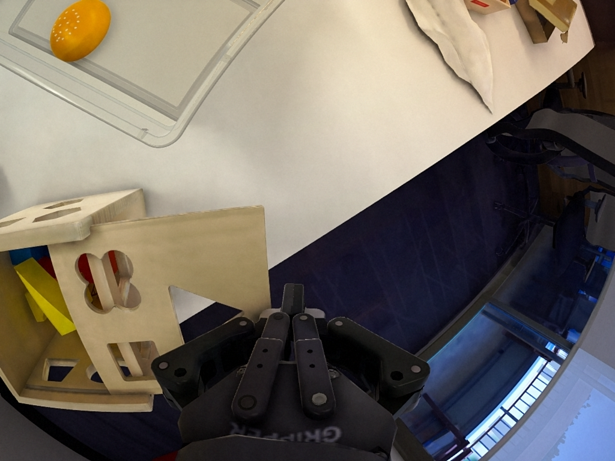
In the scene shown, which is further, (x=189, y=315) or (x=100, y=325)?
(x=189, y=315)

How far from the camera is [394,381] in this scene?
9.3 centimetres

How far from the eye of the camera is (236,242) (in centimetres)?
14.4

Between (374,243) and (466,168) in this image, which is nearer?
(374,243)

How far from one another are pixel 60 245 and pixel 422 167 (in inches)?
15.05

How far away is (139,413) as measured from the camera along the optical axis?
1.080 metres

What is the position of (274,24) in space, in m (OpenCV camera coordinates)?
(-0.035, -0.216, 0.225)

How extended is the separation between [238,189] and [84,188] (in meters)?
0.164

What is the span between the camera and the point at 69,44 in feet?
0.458

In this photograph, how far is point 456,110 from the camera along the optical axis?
0.332 m

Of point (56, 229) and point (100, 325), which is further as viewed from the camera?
point (100, 325)

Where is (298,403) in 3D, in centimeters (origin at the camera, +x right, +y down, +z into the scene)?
(-0.4, 6.5, 8.8)

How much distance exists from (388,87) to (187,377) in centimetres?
33.9

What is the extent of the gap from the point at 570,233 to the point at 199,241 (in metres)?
1.962

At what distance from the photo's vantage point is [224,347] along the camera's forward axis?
0.130m

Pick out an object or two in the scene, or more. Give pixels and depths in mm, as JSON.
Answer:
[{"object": "chair", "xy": [591, 134], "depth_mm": 546}, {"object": "crumpled tissue", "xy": [461, 39], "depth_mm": 282}, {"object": "toy bun", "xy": [84, 24], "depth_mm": 137}]

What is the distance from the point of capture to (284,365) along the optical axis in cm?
10.7

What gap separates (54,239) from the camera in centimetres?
9.6
